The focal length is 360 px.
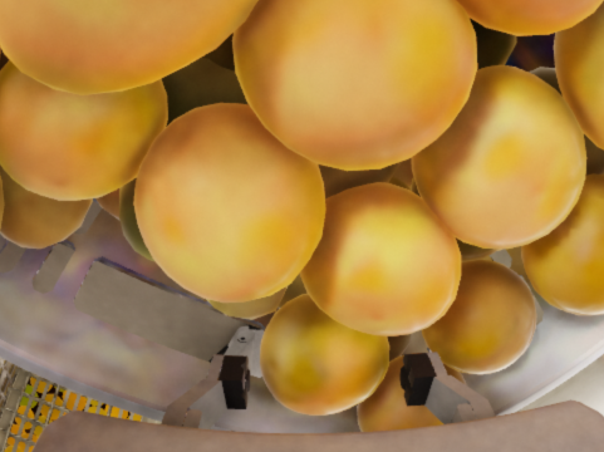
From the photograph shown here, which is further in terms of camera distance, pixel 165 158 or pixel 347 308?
pixel 347 308

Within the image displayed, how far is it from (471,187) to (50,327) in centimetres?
17.1

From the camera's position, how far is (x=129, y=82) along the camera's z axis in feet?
0.215

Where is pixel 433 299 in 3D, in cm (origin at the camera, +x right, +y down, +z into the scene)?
(4.3, 2.3, 10.8)

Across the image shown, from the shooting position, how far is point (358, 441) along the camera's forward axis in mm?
90

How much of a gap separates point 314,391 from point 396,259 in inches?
2.82

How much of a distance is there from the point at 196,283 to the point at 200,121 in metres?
0.047

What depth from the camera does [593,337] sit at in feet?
0.423

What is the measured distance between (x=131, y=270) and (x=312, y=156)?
13.9cm

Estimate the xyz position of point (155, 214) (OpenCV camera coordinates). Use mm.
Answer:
(-41, -4, 95)

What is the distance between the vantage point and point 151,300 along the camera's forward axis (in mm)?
491

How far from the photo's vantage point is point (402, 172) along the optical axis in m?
0.177

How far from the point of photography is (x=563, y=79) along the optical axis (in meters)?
0.085

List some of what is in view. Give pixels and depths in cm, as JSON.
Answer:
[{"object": "fruit", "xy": [396, 43], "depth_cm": 6.3}]

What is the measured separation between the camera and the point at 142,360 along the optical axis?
14.4cm

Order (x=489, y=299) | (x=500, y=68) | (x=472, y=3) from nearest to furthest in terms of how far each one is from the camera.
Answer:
(x=472, y=3)
(x=500, y=68)
(x=489, y=299)

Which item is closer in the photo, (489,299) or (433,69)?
(433,69)

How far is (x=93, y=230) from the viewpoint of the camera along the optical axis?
17.7cm
